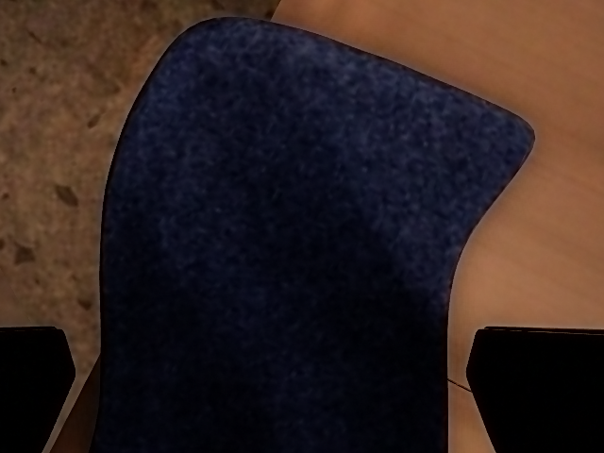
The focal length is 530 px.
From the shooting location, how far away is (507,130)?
10.3 cm

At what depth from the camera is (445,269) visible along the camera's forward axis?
0.331ft

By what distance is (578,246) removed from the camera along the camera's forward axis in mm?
124

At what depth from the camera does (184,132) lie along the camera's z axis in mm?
101

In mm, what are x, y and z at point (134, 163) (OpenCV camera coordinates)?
(-32, -12, 100)

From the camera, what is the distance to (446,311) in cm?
10.1

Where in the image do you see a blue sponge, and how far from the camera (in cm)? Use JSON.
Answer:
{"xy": [335, 280], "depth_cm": 10.0}

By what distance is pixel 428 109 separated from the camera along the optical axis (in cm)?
10.3

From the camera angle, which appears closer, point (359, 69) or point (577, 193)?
point (359, 69)

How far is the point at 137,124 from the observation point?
101 mm

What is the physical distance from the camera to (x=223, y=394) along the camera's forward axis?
0.098m

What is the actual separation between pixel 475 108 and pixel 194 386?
0.247ft

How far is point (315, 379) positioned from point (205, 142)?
50 millimetres

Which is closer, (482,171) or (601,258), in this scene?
(482,171)

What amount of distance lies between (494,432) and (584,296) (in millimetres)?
53

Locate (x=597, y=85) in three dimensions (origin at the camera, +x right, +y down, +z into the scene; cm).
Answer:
(7.0, -3.3, 12.6)

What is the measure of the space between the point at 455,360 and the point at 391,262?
0.118 ft
